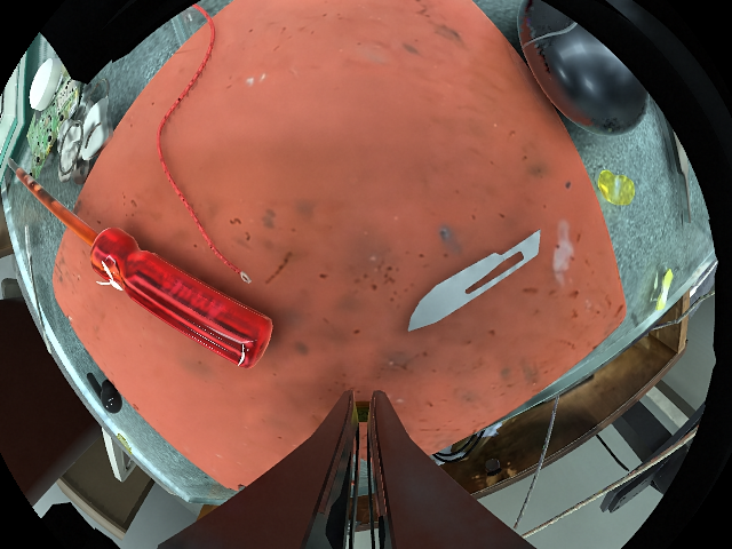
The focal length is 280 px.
[request] How far off is the scalpel blade located at (445,302) from whoever took this picture in metres?
[reply] approx. 0.094 meters
[request] Need depth of the black wireless earbud located at (113,402) from the camera. In metres, please.
[reply] approx. 0.116 meters
[request] Tell me how far into the scene the red screwdriver located at (117,256) sits, measured from the camera. In metres, please.
[reply] approx. 0.075 meters
[request] Find the depth of point (492,120). In metres, please.
[reply] approx. 0.077 meters
[request] If you measured from the camera, would point (130,395) or point (388,135) be closer?
[reply] point (388,135)
[request] distance from camera to point (278,187) in metres?
[reply] approx. 0.085 meters
[request] How far from the camera would you say point (423,135) is in metres?
[reply] approx. 0.080 meters
[request] How far off is point (222,524) from whoever took this picture in metres?
[reply] approx. 0.027 meters
